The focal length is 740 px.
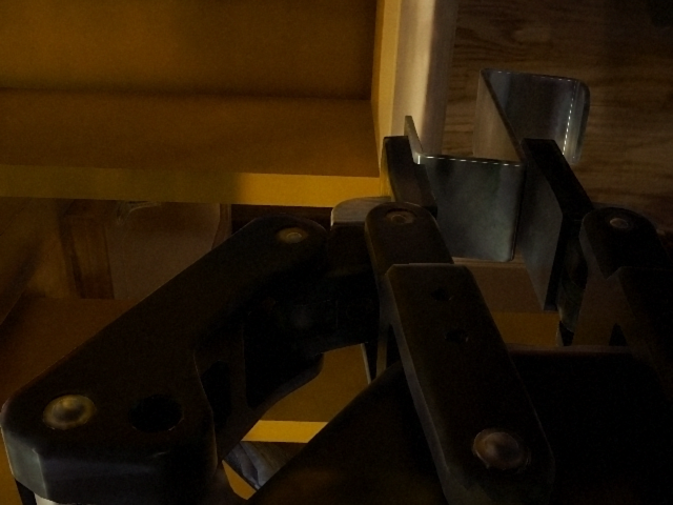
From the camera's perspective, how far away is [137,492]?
0.265 ft

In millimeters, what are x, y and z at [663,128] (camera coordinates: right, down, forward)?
(499, -189, 1136)

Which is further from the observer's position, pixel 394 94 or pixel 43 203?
pixel 43 203

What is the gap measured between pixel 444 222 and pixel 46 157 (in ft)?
0.60

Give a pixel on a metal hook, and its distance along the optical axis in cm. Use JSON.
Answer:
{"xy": [490, 197], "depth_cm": 15.4}

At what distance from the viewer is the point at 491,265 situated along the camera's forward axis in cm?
104.8

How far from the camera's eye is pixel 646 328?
0.09 metres

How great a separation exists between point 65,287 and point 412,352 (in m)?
0.41

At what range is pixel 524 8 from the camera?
3.437ft

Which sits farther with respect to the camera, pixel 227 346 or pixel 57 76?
pixel 57 76

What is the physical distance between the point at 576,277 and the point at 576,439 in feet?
0.16

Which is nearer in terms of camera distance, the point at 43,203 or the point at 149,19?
the point at 149,19

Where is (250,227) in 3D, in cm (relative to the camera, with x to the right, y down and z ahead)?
(-1.4, -0.4, 12.0)

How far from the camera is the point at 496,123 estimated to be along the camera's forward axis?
17.9 centimetres

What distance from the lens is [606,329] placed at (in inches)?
4.21

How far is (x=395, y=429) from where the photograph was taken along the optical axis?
0.09m

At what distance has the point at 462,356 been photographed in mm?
85

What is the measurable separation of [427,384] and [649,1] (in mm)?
1112
